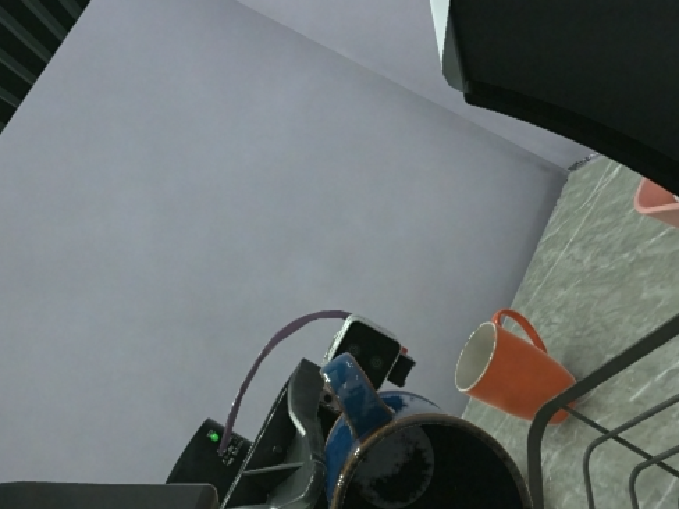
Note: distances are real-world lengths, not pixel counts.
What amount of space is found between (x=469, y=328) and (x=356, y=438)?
653mm

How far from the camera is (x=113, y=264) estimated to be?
71.3cm

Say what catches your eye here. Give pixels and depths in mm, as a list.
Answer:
- black wire dish rack [586, 383]: 285 mm
- orange mug [490, 349]: 529 mm

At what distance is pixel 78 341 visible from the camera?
2.292 feet

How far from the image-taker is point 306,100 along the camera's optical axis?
768 millimetres

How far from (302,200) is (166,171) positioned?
0.766ft

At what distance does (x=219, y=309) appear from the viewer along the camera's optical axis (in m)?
0.727

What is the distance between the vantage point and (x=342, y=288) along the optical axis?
75.2 centimetres

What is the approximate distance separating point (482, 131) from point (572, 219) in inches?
9.19

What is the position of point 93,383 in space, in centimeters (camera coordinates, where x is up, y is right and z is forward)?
(-20.0, -38.5, 69.7)

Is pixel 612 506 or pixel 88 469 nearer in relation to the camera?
pixel 612 506

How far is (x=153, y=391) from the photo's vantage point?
70.6 centimetres

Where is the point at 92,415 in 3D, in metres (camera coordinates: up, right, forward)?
(-0.248, -0.383, 0.693)

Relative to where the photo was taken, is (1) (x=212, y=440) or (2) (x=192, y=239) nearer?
(1) (x=212, y=440)

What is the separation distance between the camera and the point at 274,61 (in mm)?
768

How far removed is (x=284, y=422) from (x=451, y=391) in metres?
0.564

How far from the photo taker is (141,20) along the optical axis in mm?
749

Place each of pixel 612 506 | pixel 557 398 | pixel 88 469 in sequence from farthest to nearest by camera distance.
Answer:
pixel 88 469
pixel 612 506
pixel 557 398
